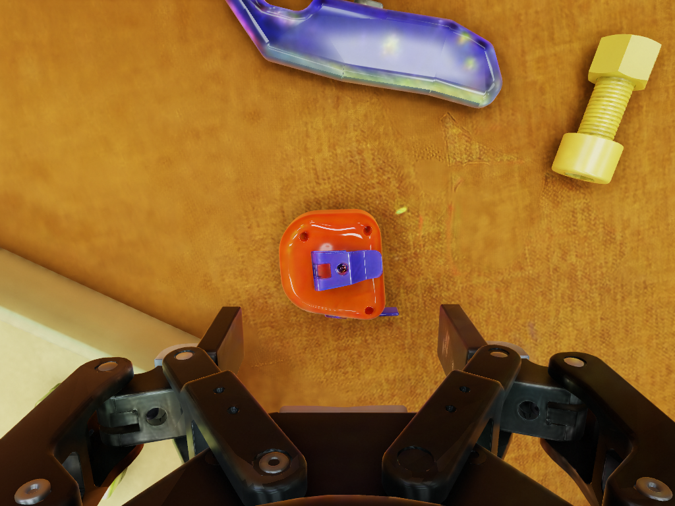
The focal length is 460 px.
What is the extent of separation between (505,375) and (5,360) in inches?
11.36

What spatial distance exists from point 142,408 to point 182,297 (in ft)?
0.50

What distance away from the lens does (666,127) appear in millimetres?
244

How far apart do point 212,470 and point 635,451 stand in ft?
0.26

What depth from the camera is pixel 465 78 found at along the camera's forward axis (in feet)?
0.72

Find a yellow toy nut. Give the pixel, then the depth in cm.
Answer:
[625, 49], 21.2 cm

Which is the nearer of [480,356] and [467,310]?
[480,356]

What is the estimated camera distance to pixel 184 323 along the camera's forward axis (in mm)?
271

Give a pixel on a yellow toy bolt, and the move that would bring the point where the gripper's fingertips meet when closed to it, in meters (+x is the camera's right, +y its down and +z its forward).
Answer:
[581,155], offset (0.115, -0.074, 0.041)

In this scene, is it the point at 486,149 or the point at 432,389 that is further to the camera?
the point at 432,389

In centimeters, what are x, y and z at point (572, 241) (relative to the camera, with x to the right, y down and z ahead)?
(13.2, -0.6, 25.8)

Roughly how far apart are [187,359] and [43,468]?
0.143 ft

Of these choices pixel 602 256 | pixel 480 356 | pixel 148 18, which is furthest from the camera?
pixel 602 256

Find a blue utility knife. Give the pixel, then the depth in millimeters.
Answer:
(399, 53), 219 millimeters

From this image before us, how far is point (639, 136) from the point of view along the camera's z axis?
246mm

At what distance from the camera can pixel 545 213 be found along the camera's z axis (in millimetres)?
255

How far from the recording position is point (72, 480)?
8.2 centimetres

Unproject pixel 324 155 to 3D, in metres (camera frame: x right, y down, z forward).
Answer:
(-0.007, -0.052, 0.248)

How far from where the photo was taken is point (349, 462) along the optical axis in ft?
0.29

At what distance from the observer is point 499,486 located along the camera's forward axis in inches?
3.26
